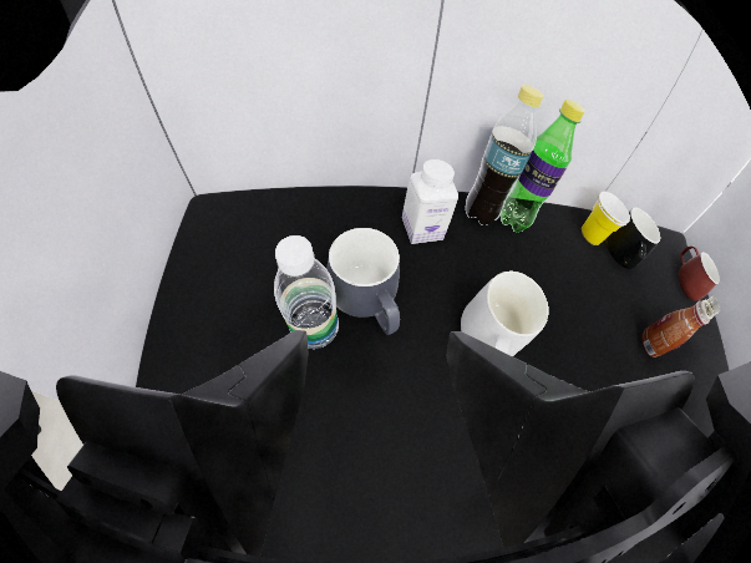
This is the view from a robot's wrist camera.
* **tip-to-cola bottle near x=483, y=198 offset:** 187 mm to the right, then 36 mm up, then 369 mm forward
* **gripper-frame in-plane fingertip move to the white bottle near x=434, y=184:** 91 mm to the right, then 51 mm up
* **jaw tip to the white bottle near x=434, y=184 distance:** 322 mm
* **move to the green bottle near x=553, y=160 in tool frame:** 256 mm to the right, then 104 mm up, then 286 mm forward
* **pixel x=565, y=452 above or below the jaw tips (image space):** below
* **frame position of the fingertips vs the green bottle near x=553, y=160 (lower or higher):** lower
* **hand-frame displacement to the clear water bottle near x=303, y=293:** 54 mm to the left, then 41 mm down, then 160 mm forward
